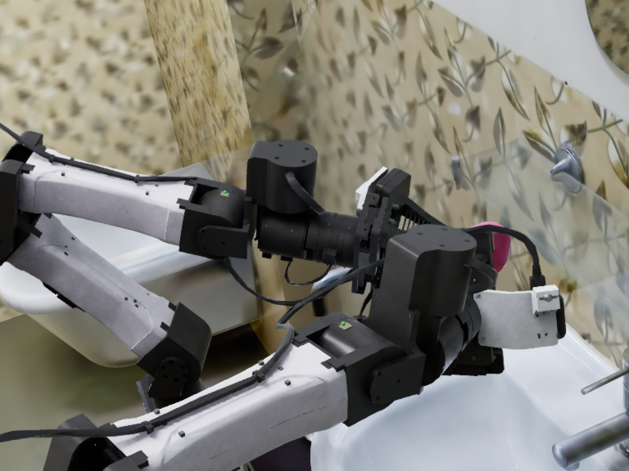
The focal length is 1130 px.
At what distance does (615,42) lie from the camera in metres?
1.135

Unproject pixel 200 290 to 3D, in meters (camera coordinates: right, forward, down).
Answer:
(-0.259, 2.564, 0.126)

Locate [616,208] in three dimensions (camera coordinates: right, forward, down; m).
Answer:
(0.333, 1.245, -0.029)

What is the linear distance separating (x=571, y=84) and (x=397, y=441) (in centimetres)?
48.7

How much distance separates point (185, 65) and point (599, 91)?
4.978ft

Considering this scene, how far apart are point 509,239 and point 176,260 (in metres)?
1.352

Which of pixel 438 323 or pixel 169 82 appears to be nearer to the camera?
pixel 438 323

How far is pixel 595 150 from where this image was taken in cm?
124.4

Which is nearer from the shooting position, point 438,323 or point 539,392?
point 438,323

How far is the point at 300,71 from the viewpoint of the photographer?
2.162m

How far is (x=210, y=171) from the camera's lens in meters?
2.704

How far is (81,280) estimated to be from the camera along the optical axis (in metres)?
1.280

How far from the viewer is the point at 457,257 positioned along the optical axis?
0.891 metres

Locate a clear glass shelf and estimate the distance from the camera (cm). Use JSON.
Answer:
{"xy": [626, 266], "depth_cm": 115.4}

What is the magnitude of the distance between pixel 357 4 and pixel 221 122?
701 mm

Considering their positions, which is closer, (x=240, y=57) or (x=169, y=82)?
(x=240, y=57)

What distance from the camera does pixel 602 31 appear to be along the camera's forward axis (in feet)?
3.776

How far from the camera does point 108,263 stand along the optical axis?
4.301ft
